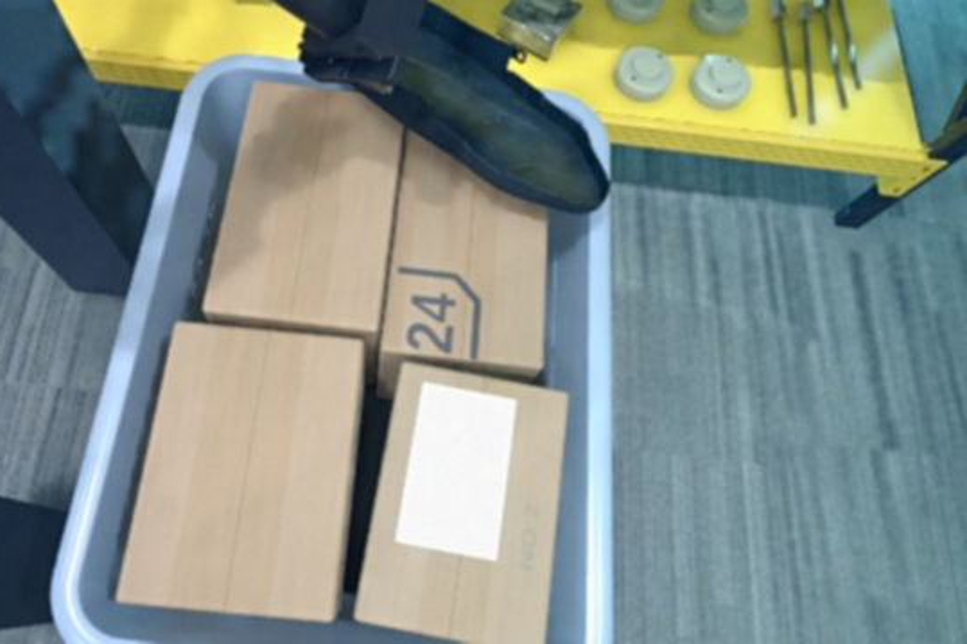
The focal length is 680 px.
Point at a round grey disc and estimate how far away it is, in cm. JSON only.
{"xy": [718, 81], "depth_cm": 106.8}
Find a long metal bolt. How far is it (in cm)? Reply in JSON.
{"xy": [779, 8], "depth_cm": 114.9}
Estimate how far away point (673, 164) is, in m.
1.31
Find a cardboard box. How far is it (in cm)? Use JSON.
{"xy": [225, 542], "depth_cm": 52.9}
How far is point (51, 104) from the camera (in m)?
0.76
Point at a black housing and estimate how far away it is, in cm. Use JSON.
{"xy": [442, 92], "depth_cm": 69.7}
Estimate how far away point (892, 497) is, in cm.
110.3
